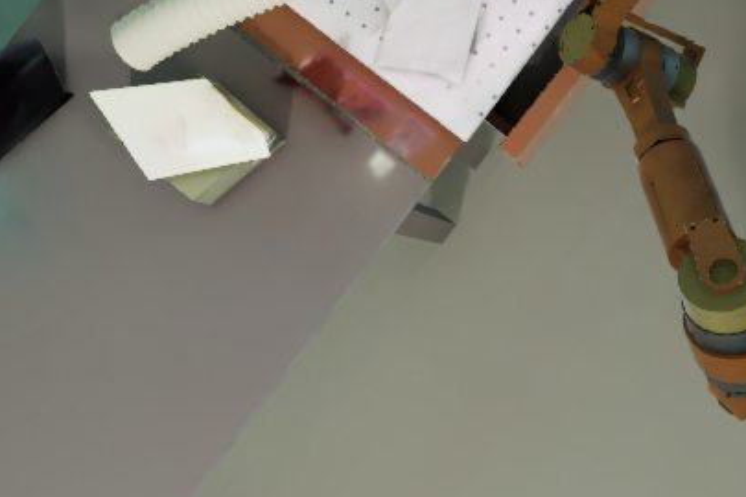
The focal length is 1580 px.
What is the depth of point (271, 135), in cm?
183.2
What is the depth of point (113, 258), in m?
1.914
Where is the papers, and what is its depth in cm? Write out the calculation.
Pixel: (192, 111)
Opposite edges: (172, 83), (189, 171)
Size in the image = √((189 − 172)² + (171 − 83)²) = 90 px
Actual size ≈ 10.6 cm
Depth = focal length × actual size ÷ size in the image = 1580 × 10.6 ÷ 90 = 186.1 cm
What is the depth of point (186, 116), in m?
1.830
